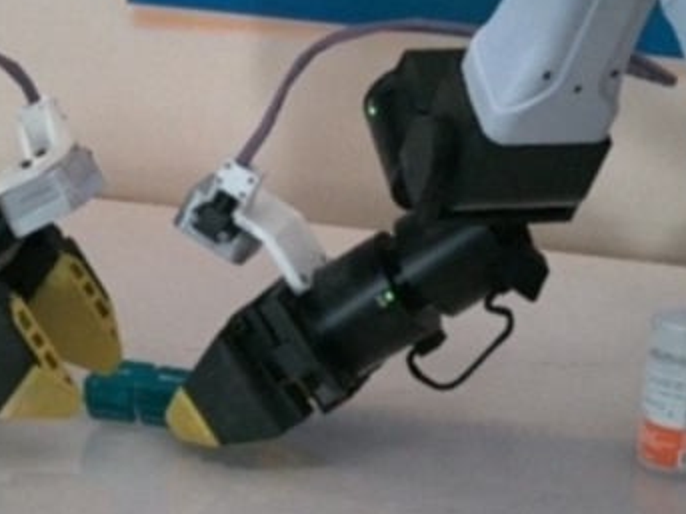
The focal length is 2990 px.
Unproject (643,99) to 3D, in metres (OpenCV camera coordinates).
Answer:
(0.190, -0.100, 1.906)

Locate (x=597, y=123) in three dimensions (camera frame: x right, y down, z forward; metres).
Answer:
(0.117, -0.062, 1.386)

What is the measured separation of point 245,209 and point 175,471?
136mm

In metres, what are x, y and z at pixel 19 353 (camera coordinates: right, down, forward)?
(-0.157, 0.047, 1.450)

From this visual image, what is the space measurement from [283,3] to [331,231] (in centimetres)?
15.1

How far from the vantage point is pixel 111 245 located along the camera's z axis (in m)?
1.878

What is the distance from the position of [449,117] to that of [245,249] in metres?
0.151

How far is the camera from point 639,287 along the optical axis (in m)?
1.858

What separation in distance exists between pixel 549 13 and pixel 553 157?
3.59 inches

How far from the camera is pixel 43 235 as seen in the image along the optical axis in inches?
60.03

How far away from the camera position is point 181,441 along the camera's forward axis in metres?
1.539

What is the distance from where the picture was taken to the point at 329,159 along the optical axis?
196.0 cm

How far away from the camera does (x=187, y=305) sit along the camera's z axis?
1.766 meters

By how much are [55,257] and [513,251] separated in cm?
24.1

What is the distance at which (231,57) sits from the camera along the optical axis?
1.955m

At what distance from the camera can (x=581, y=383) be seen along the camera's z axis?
65.75 inches

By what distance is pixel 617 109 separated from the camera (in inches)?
54.56

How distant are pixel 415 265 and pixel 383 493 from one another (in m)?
0.115
